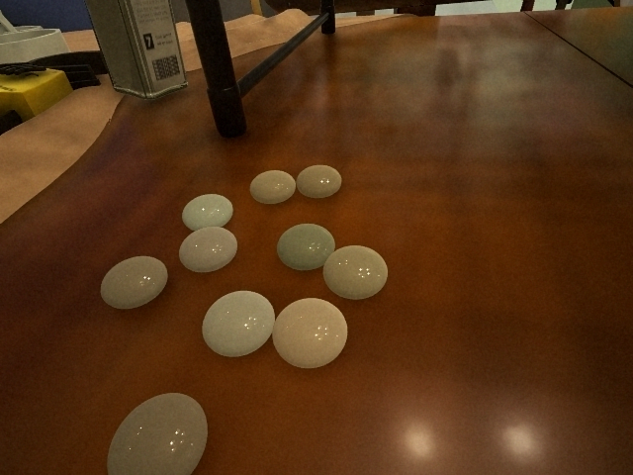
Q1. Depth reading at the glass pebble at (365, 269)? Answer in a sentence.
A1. The camera is 91 mm from the glass pebble at (365, 269).

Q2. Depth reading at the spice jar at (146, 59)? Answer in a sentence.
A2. The camera is 228 mm from the spice jar at (146, 59).

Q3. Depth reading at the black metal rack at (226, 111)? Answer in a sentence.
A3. The camera is 175 mm from the black metal rack at (226, 111).

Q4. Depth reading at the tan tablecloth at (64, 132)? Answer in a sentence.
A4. The camera is 196 mm from the tan tablecloth at (64, 132).

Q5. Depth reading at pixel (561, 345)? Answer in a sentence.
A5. The camera is 80 mm from pixel (561, 345).

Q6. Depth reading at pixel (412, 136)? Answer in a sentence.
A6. The camera is 172 mm from pixel (412, 136).

